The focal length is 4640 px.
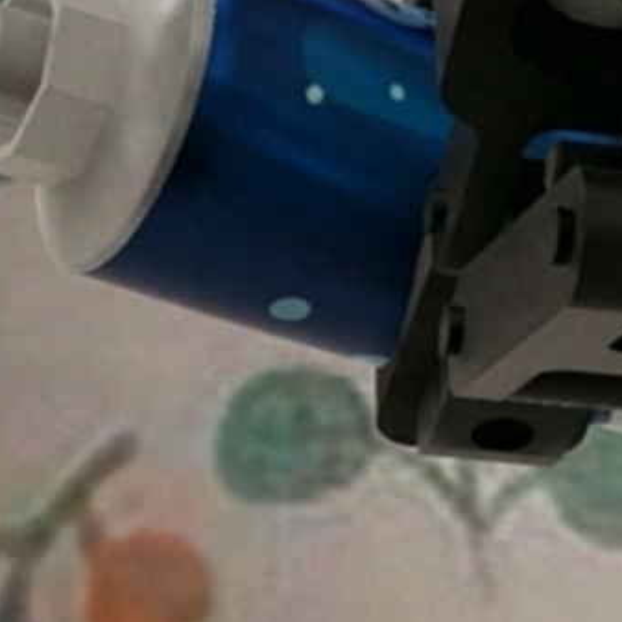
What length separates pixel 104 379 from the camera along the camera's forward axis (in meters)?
0.62

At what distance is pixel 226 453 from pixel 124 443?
1.4 cm

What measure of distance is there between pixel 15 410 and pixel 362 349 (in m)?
0.15

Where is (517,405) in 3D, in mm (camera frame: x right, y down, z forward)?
(21, 9, 464)

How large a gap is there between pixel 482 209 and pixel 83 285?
20.0cm

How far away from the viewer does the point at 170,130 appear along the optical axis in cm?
45.2

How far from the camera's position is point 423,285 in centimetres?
45.9

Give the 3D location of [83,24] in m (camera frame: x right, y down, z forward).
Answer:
(-0.022, -0.028, 0.457)

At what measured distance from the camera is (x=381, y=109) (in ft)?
1.51

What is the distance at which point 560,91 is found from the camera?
42.6 centimetres

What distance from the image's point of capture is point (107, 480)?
2.011 feet

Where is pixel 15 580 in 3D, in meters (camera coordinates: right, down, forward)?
(-0.038, 0.035, 0.604)

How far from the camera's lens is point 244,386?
0.62 metres

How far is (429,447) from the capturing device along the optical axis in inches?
18.56

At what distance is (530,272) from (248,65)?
6.4cm

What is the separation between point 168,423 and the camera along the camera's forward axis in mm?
618
